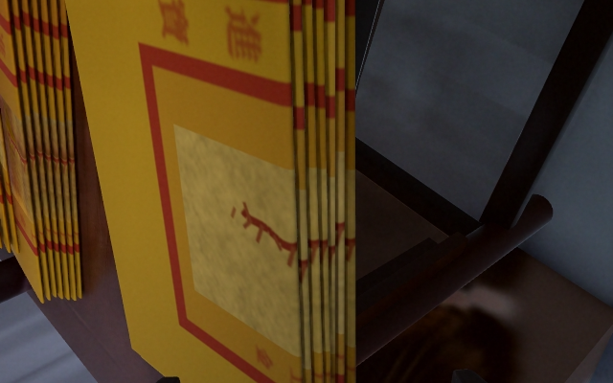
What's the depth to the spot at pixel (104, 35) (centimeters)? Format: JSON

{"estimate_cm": 22.4}

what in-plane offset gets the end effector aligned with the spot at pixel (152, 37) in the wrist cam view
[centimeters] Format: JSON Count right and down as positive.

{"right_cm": -4.9, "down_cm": -3.2}

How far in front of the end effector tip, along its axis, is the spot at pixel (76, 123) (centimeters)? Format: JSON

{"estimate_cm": 22.8}

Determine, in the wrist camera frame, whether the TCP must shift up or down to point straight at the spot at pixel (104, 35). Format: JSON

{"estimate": "up"}

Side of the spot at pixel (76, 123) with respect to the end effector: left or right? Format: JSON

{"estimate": "left"}

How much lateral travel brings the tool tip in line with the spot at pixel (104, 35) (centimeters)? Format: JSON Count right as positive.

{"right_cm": -7.0}

